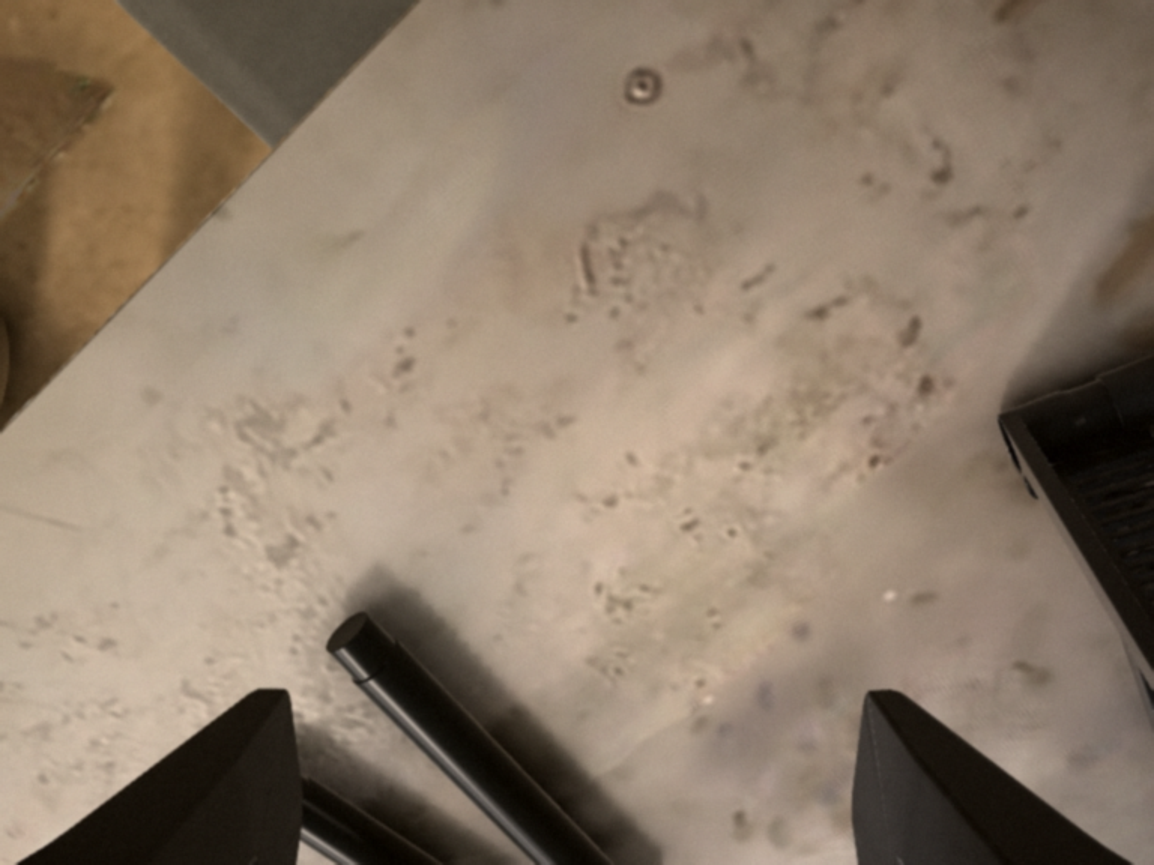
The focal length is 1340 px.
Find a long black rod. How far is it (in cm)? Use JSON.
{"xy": [472, 768], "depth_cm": 39.1}
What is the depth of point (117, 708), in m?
0.41
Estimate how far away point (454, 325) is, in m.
0.35
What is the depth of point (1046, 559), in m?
0.38
